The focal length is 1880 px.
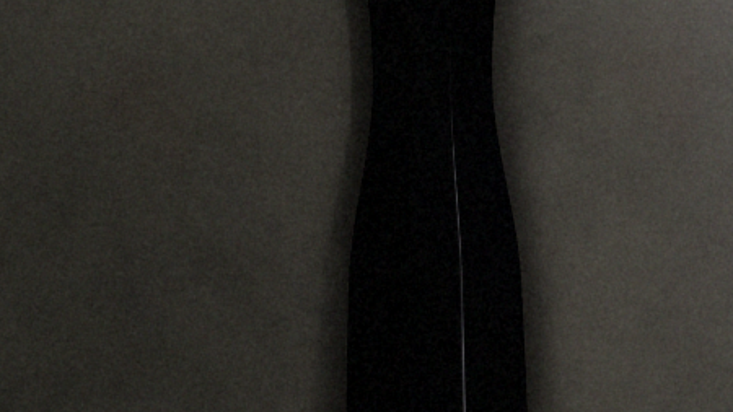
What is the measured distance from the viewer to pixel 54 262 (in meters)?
0.275

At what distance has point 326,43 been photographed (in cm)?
26.8

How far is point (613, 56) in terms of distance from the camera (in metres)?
0.266

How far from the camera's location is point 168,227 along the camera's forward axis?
273 millimetres

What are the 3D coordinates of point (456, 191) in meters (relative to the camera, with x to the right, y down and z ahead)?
(0.012, -0.002, 0.259)

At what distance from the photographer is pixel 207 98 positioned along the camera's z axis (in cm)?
27.0

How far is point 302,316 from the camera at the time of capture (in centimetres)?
27.4

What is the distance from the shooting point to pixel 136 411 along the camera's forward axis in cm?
27.8

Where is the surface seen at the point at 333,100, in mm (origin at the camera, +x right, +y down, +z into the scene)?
(-5, -15, 269)

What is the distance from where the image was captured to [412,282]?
0.853 feet

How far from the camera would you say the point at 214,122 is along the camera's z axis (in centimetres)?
27.1

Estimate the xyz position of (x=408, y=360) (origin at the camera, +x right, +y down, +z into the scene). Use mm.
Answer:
(6, 21, 260)
